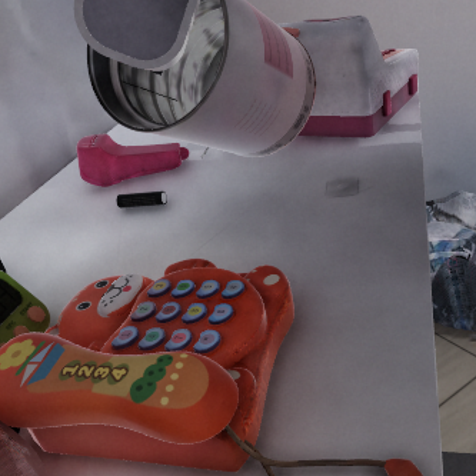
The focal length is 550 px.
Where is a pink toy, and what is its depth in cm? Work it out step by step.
Pixel: (127, 160)
Edge pixels: (78, 160), (182, 160)
Size in the image = 182 - 78 = 104 px
Physical size ≈ 11.2 cm
Depth = focal length · physical size / size in the image = 550 · 11.2 / 104 = 59.2 cm
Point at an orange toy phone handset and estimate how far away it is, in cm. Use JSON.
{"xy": [196, 398], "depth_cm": 23.6}
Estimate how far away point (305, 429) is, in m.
0.28
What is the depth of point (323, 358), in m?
0.32
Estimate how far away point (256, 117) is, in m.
0.45
